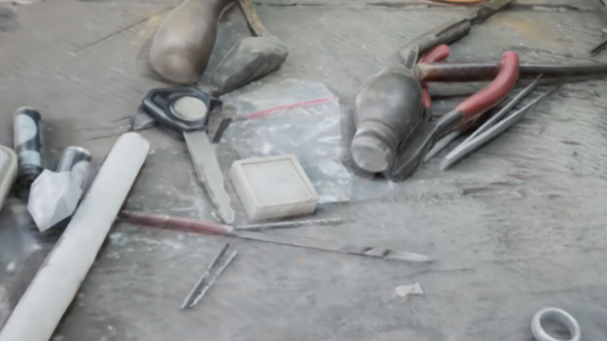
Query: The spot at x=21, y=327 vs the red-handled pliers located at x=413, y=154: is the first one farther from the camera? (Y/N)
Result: N
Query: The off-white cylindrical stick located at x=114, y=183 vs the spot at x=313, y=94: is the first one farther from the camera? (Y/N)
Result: N
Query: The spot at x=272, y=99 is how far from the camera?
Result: 46.8 centimeters
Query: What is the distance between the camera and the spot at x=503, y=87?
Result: 47.7 centimeters
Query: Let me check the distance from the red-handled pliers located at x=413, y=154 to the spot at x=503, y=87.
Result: 6.8 centimeters
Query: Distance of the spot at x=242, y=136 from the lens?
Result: 44.3 centimeters
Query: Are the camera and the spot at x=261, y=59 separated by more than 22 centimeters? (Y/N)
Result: Y
